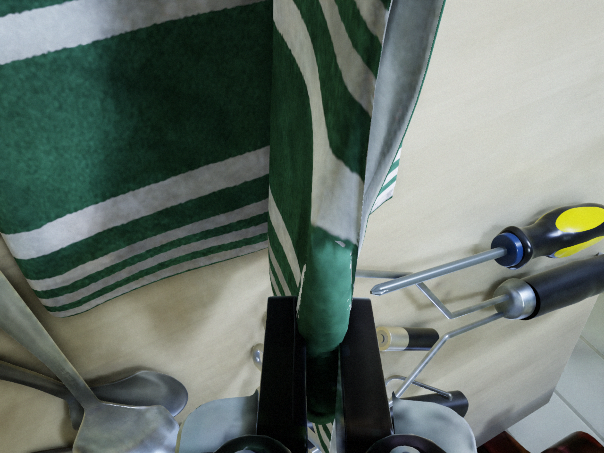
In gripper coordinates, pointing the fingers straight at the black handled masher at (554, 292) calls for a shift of 6.3 inches to the right and 5.6 inches down.
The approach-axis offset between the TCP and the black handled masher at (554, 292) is 9.5 inches.
